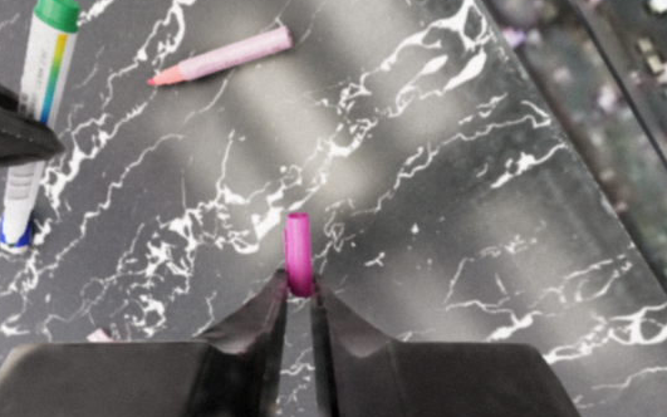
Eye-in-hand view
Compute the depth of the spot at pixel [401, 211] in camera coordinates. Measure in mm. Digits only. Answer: 188
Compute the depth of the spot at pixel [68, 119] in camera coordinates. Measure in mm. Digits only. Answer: 199
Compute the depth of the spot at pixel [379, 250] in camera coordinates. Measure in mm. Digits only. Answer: 196
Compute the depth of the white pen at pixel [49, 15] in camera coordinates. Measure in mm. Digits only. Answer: 79
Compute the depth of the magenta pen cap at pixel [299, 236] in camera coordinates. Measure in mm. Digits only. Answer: 127
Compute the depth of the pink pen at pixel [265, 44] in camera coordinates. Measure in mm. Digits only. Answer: 162
